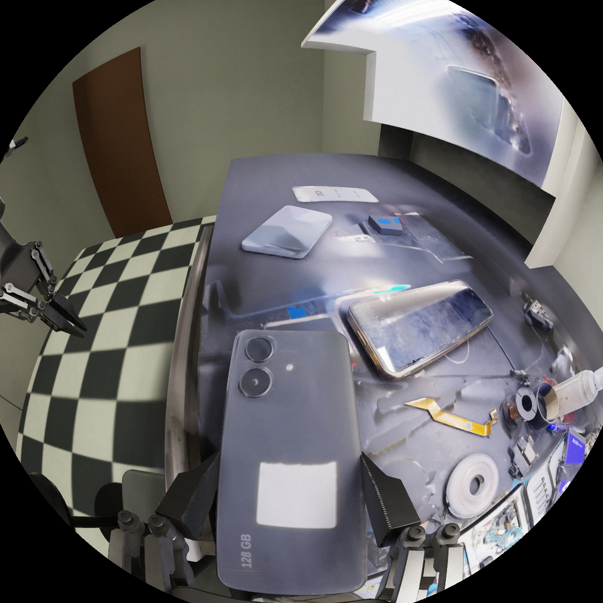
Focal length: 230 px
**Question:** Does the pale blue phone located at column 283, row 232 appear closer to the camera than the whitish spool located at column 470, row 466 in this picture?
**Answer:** Nope

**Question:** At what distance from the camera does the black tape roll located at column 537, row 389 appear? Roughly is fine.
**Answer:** About 0.12 metres

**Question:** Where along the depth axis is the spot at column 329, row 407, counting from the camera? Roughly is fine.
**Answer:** About 0.12 metres

